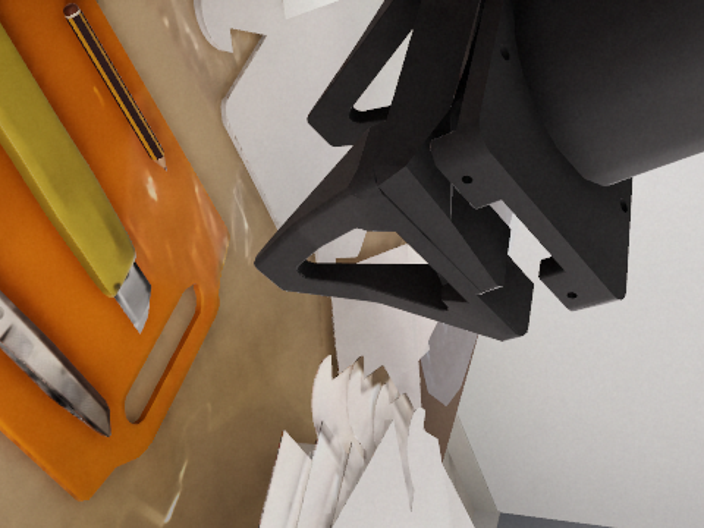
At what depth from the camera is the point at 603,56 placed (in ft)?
0.664

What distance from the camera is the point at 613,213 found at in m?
0.233

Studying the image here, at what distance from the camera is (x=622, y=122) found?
0.682 ft

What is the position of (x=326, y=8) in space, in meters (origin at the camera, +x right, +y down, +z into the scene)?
(-0.017, -0.169, 0.616)

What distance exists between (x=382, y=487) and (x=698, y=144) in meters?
0.352

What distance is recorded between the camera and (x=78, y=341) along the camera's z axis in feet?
1.369

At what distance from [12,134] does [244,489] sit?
0.266 m

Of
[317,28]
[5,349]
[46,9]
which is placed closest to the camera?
[5,349]

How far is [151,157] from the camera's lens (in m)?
0.457

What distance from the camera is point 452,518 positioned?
2.146ft

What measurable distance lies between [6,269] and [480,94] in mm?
249

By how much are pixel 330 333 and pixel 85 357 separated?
24.7 centimetres

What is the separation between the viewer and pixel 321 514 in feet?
1.506

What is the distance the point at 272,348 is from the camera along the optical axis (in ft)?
1.887

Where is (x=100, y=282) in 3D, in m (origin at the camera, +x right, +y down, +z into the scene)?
(-0.113, 0.008, 0.422)

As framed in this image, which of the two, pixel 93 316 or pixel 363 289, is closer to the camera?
pixel 363 289

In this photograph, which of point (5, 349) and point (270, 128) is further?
point (270, 128)
